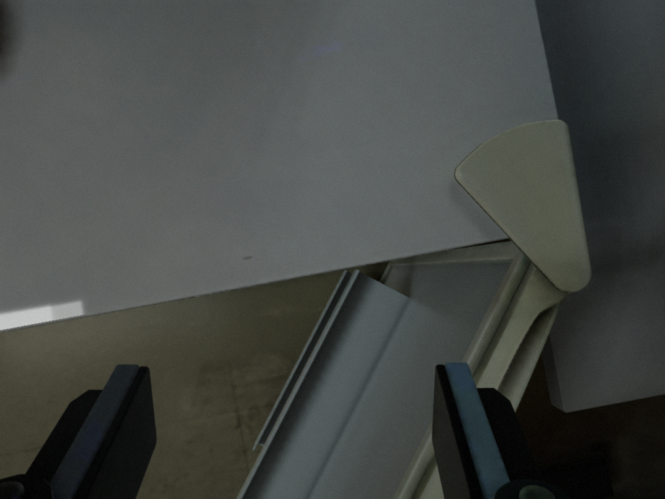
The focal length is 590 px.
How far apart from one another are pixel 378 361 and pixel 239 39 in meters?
0.51

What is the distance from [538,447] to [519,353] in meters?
0.91

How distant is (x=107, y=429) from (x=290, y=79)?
1.004 ft

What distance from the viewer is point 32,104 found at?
37.4 centimetres

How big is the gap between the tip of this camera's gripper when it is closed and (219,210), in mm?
253

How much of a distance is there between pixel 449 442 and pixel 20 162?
353 millimetres

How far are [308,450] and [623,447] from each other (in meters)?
0.77

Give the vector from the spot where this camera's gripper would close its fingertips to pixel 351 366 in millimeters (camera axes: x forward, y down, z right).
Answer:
(651, 123, 33)

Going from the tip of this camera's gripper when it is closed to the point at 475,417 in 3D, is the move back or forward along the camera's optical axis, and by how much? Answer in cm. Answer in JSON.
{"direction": "back", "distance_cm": 2.7}

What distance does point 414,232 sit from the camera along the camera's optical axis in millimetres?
377

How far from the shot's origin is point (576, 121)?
0.52 meters

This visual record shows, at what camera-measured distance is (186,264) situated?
1.222 ft

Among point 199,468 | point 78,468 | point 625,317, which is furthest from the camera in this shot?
point 199,468

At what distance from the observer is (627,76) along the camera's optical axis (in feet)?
1.70

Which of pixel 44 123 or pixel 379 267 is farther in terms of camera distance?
pixel 379 267

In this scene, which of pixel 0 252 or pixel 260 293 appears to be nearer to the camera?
pixel 0 252

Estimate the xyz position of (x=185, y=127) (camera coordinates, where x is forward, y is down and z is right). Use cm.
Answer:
(37.6, -7.8, -9.3)

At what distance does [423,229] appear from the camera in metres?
0.38

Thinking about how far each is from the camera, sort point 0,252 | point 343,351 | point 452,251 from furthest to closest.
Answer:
point 343,351 > point 452,251 > point 0,252

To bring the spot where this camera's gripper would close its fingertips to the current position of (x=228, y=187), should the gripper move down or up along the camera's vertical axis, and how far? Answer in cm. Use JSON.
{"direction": "up", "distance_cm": 7.1}

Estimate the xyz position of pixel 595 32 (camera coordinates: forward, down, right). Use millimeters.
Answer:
(518, -189, 230)

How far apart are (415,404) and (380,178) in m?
0.21

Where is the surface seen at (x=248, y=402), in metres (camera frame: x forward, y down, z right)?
(1.198, 0.309, -0.170)

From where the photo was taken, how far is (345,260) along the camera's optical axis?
1.230 ft

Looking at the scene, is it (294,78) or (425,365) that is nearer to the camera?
(294,78)

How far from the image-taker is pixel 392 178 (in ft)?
1.24

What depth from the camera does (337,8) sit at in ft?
1.25
